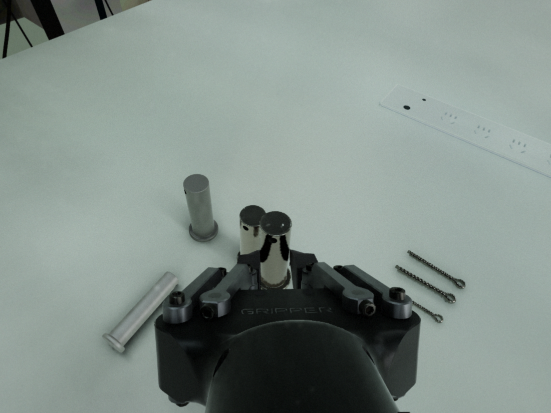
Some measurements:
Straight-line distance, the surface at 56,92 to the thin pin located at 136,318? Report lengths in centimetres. Somewhere around 33.4 centimetres.
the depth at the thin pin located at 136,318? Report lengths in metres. That's 0.243 metres.
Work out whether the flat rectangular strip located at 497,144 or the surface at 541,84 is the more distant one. It would be the surface at 541,84.
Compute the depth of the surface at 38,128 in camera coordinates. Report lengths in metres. Roughly 0.379 metres from the viewpoint.
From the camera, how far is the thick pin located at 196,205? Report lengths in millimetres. Roughly 266 millimetres from the viewpoint.
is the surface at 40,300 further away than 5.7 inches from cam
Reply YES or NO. YES
